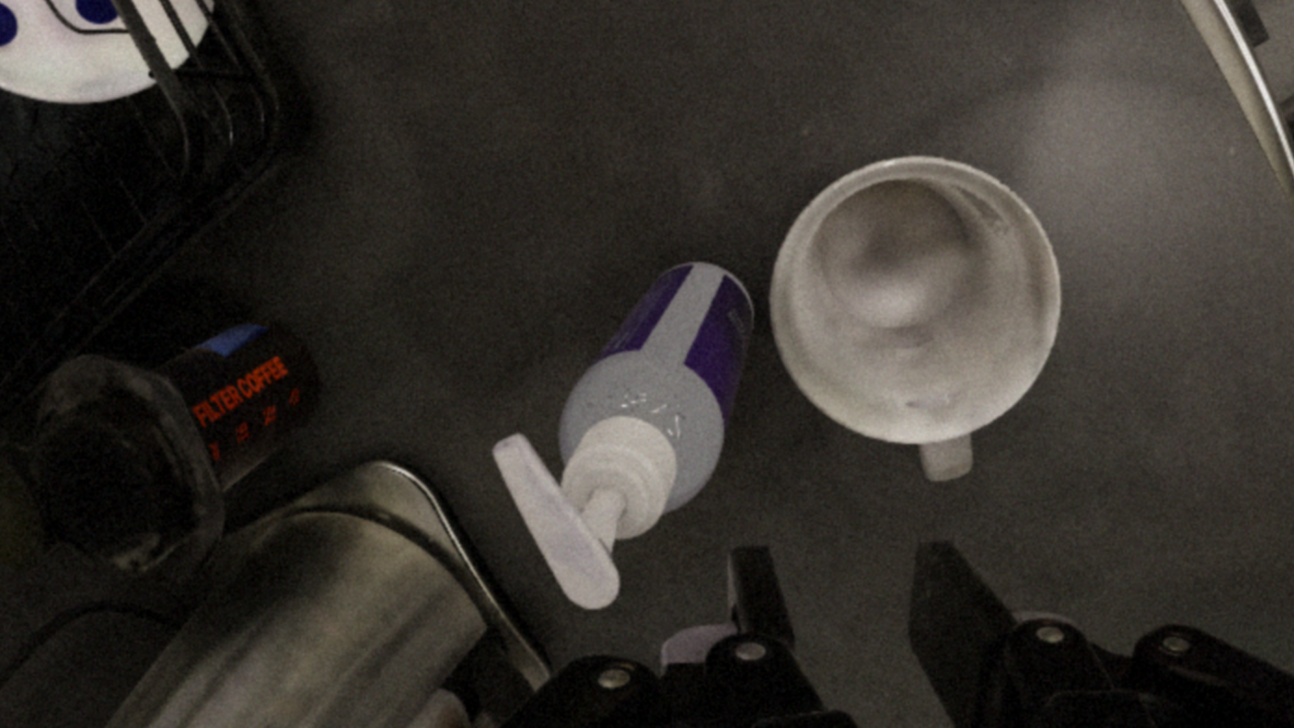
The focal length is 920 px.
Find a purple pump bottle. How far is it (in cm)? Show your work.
Position in the image: (672, 385)
Edges: (584, 372), (703, 488)
Span in the image = √((703 − 584)² + (488 − 372)²) = 166 px
Actual span ≈ 4.6 cm
Distance from the camera = focal length × actual span ÷ span in the image = 920 × 4.6 ÷ 166 = 25.5 cm
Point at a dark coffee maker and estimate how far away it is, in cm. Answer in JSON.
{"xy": [223, 409], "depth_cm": 35.2}
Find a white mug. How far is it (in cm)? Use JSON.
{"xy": [860, 320], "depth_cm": 36.6}
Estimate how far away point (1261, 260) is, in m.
0.337
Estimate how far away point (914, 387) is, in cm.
31.9
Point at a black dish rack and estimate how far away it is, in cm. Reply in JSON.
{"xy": [77, 255], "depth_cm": 40.6}
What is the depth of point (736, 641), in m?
0.122
